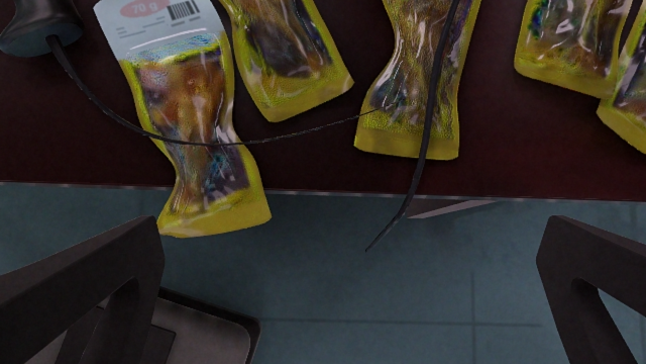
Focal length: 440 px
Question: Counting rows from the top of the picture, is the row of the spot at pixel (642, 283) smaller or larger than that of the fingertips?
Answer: The row number is larger for the spot at pixel (642, 283).

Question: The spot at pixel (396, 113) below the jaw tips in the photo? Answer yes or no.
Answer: No.

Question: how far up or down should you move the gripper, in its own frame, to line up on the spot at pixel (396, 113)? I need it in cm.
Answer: Shift 5.2 cm down.

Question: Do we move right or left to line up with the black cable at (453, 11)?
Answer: I'd say right.

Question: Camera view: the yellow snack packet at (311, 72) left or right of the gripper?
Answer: Left, no doubt.

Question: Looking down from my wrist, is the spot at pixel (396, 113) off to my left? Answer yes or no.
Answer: No.

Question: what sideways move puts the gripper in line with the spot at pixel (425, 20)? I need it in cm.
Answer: 6.3 cm right, roughly.

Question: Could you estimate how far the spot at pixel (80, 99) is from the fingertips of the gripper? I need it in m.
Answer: It measures 0.285 m.

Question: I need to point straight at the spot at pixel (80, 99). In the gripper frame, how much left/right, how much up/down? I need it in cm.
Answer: Move the gripper 17.9 cm left and 4.8 cm down.

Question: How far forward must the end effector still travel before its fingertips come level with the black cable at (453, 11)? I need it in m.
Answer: Around 0.210 m to go.

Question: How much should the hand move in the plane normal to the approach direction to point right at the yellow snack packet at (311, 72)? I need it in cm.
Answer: Move 1.5 cm left and 2.9 cm down.

